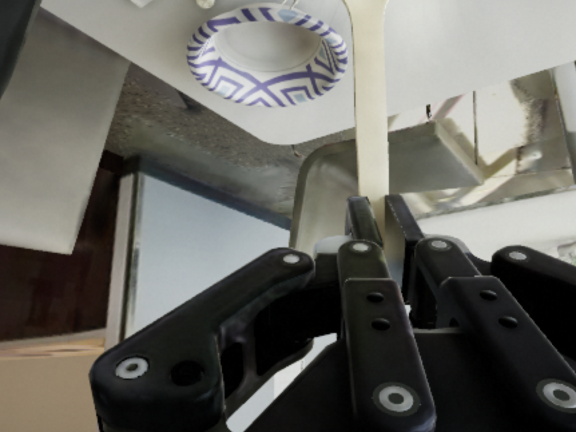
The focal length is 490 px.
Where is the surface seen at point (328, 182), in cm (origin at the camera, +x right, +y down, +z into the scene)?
(13.4, -11.1, 161.8)

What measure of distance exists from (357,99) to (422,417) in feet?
0.406

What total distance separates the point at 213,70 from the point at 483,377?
1.452ft

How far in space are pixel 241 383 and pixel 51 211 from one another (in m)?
0.901

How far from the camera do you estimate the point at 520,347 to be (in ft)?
0.274

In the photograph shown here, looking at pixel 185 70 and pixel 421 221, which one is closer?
pixel 185 70

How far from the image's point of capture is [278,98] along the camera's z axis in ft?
1.698

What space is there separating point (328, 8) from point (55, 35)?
0.672m

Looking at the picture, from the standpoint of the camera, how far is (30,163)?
88.4cm

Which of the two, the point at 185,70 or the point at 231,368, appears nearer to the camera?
the point at 231,368

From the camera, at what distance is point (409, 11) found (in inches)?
17.16

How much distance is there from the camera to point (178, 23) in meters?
0.450

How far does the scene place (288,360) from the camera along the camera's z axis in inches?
4.88

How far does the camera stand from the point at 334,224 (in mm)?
1672

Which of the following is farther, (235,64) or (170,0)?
(235,64)

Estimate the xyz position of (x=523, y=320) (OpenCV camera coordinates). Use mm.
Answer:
(44, 19, 90)

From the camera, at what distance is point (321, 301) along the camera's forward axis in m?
0.122
